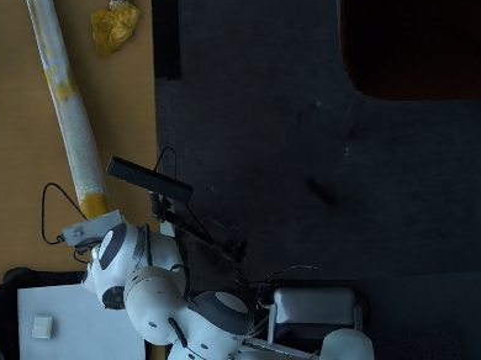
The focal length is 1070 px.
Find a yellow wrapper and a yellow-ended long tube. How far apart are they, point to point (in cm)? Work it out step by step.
Yellow wrapper: at (117, 20), depth ≈ 279.2 cm
Yellow-ended long tube: at (49, 37), depth ≈ 272.8 cm
Gap across the image ≈ 17.8 cm
Depth gap = 279.2 - 272.8 = 6.4 cm
Straight-line distance = √(gap across the image² + depth gap²) = √(17.8² + 6.4²) = 18.9 cm
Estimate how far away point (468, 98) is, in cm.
300.3
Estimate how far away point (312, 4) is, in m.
3.589
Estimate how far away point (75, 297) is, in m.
2.585
